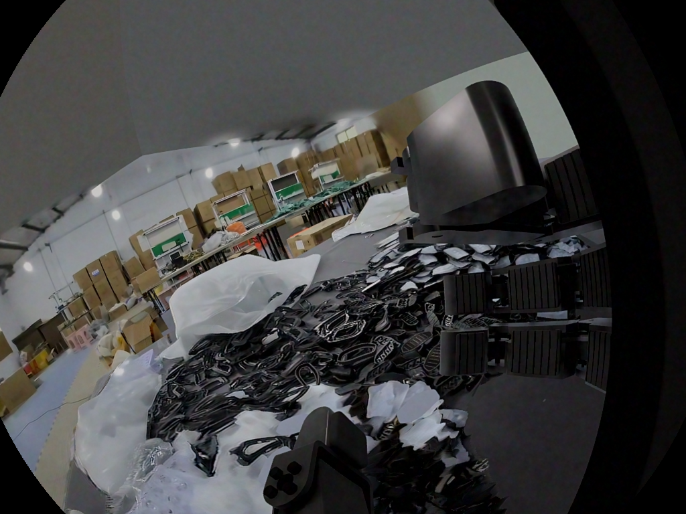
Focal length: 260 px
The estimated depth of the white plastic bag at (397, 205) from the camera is 1173 mm.
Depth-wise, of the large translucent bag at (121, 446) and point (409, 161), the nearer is point (409, 161).
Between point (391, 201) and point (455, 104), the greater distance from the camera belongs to point (391, 201).
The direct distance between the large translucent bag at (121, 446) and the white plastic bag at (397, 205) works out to 1248 mm.
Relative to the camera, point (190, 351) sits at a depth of 550 mm.
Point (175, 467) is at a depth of 231 mm.
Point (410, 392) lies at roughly 282 mm from the camera.
